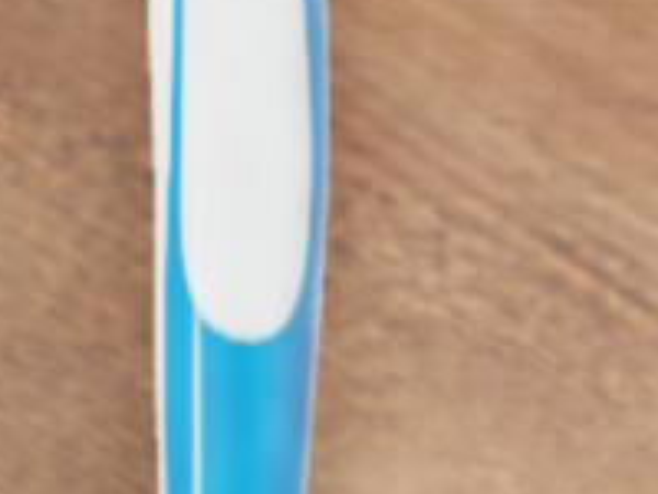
depth of the spot at (47, 93) (cm): 12.9
line length the spot at (449, 14) to the spot at (567, 294) (cm): 2.6
distance camera to the spot at (449, 14) (cm): 13.2
the spot at (100, 24) camera range (cm): 13.0
